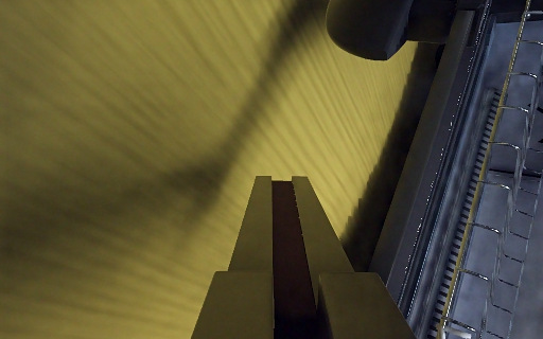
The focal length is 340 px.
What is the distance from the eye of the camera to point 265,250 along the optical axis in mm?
49

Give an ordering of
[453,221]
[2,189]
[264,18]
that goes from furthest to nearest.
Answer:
[453,221] → [264,18] → [2,189]

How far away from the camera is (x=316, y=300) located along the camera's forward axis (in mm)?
39

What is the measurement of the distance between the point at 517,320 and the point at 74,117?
43.4 centimetres

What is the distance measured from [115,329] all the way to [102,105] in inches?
2.26

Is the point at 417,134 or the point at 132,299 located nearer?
the point at 417,134

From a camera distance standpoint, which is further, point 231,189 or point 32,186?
point 231,189

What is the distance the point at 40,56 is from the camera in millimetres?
66

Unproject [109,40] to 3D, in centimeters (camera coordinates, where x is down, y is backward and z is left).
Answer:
(-2.8, -7.5, 3.5)

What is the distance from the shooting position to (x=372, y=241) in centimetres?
24.6

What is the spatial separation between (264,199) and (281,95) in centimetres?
7.0

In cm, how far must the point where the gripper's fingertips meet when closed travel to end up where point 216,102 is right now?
4.0

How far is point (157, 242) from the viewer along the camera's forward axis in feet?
0.312

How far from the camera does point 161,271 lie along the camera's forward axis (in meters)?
0.098

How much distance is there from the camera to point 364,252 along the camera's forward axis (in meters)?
0.236

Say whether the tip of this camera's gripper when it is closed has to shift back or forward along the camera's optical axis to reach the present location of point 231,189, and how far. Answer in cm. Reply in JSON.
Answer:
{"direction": "forward", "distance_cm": 3.2}

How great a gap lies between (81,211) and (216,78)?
5.1 centimetres

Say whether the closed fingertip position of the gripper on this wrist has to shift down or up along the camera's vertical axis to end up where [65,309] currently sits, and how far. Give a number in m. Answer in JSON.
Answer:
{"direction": "down", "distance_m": 0.022}

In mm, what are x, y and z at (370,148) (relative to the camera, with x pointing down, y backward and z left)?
(-13, -211, -61)

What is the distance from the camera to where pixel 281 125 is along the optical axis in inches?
5.20

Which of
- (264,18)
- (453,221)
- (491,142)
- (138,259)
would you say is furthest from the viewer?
(453,221)

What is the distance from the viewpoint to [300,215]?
0.061m

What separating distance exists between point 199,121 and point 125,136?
0.076ft

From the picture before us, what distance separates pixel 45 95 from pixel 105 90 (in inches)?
0.48

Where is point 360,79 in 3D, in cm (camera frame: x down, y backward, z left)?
(-4.7, -18.1, -4.7)

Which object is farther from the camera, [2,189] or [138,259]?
[138,259]

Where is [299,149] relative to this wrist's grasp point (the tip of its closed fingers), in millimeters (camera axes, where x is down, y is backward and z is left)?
(-18, -62, -10)
